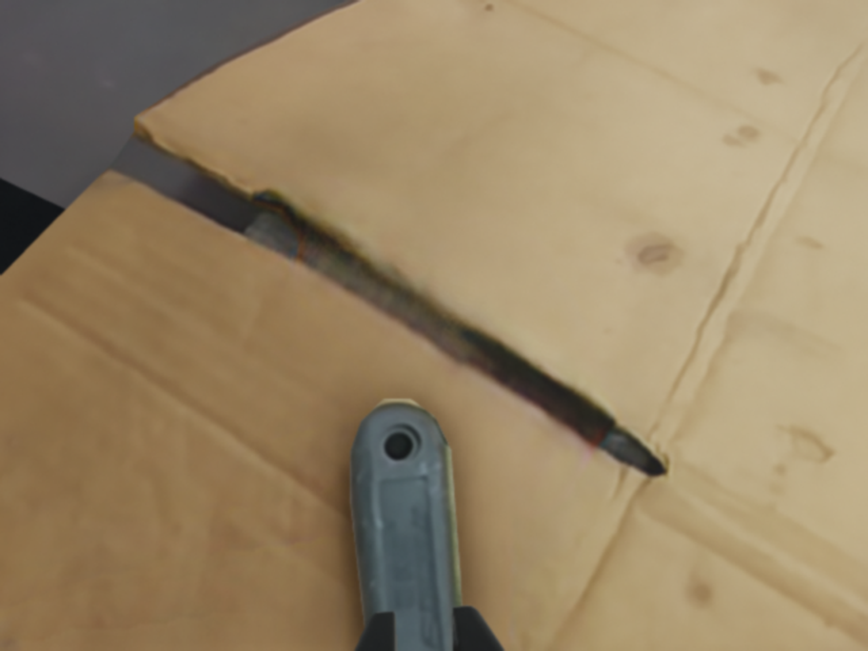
Prompt: does the gripper's pointing line pass within 0.013 m of the spot at (x=434, y=460)
Return a boolean.
Response: false

Prompt: My fingers vs the spot at (x=452, y=505): how far apart, left to right, in m?
Response: 0.011 m right

Prompt: How far must the fingertips go to be at the spot at (x=414, y=468), in m?
Response: 0.091 m

Prompt: How far forward along the tool axis does the spot at (x=452, y=505) sit relative to the gripper's fingertips, in m?
Response: 0.080 m

